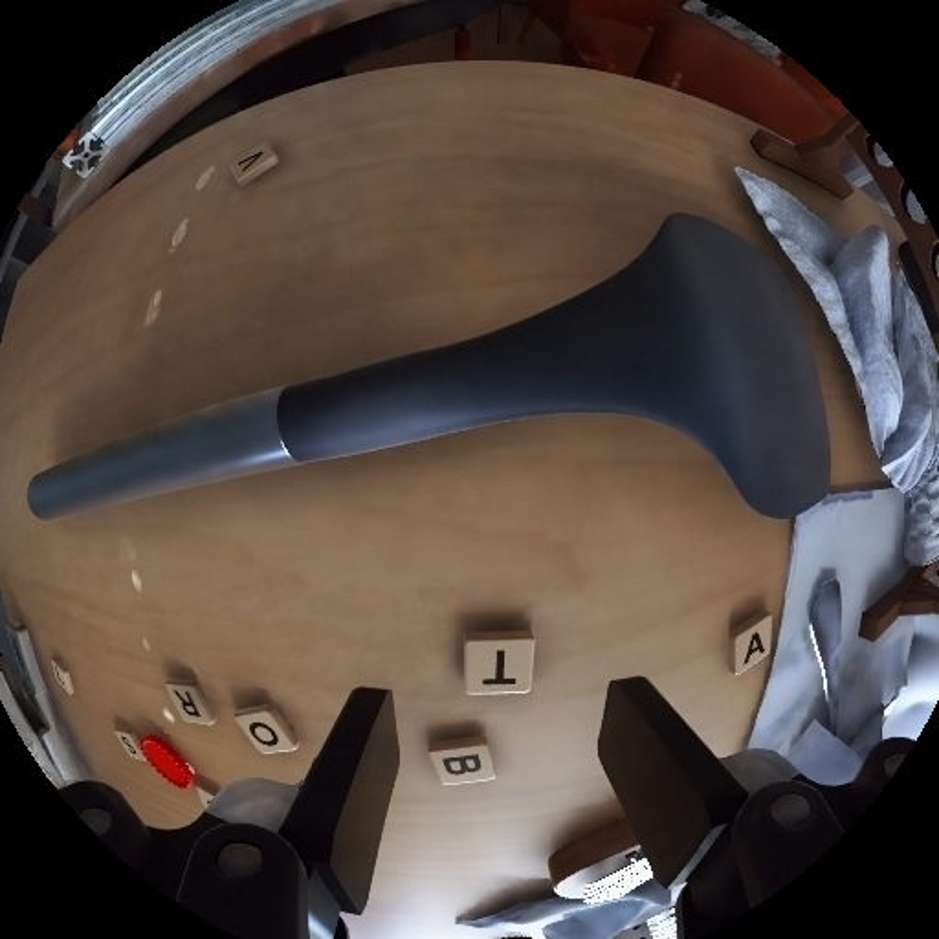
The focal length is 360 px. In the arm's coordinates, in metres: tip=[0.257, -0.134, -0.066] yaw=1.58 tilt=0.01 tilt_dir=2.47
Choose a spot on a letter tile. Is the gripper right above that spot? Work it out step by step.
Letter tile: pixel (754, 640)
Spot straight below the gripper: (492, 660)
Error right in the picture ≈ 0.092 m
Error up in the picture ≈ -0.009 m, after correcting for the viewing angle (in raw pixels, the point is above the landing spot)
Picture right, in the arm's axes = (cos(yaw), sin(yaw)) = (cos(1.58), sin(1.58)) = (-0.009, 1.000)
Picture up, in the arm's axes = (-sin(yaw), cos(yaw)) = (-1.000, -0.009)
Move = error right · picture right + error up · picture up = 0.092 · (-0.009, 1.000) + (-0.009) · (-1.000, -0.009) = (0.008, 0.092) m
New position = tip + move = (0.257, -0.134) + (0.008, 0.092) = (0.265, -0.042) m
Distance to move = √(0.008² + 0.092²) = 0.092 m
Lined up (within 0.02 m)? 0.092 ≥ 0.02, so no
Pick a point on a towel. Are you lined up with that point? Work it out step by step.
Towel: pixel (811, 261)
Spot straight below the gripper: (492, 660)
Error right in the picture ≈ 0.131 m
Error up in the picture ≈ 0.134 m
Picture right, in the arm's axes = (cos(yaw), sin(yaw)) = (cos(1.58), sin(1.58)) = (-0.009, 1.000)
Picture up, in the arm's axes = (-sin(yaw), cos(yaw)) = (-1.000, -0.009)
Move = error right · picture right + error up · picture up = 0.131 · (-0.009, 1.000) + 0.134 · (-1.000, -0.009) = (-0.135, 0.130) m
New position = tip + move = (0.257, -0.134) + (-0.135, 0.130) = (0.122, -0.004) m
Distance to move = √((-0.135)² + 0.130²) = 0.187 m
Lined up (within 0.02 m)? 0.187 ≥ 0.02, so no
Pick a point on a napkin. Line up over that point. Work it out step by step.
Napkin: pixel (839, 545)
Spot straight below the gripper: (492, 660)
Error right in the picture ≈ 0.147 m
Error up in the picture ≈ 0.019 m
Picture right, in the arm's axes = (cos(yaw), sin(yaw)) = (cos(1.58), sin(1.58)) = (-0.009, 1.000)
Picture up, in the arm's axes = (-sin(yaw), cos(yaw)) = (-1.000, -0.009)
Move = error right · picture right + error up · picture up = 0.147 · (-0.009, 1.000) + 0.019 · (-1.000, -0.009) = (-0.020, 0.147) m
New position = tip + move = (0.257, -0.134) + (-0.020, 0.147) = (0.237, 0.013) m
Distance to move = √((-0.020)² + 0.147²) = 0.148 m
Lined up to begin with (within 0.02 m)? 0.148 ≥ 0.02, so no
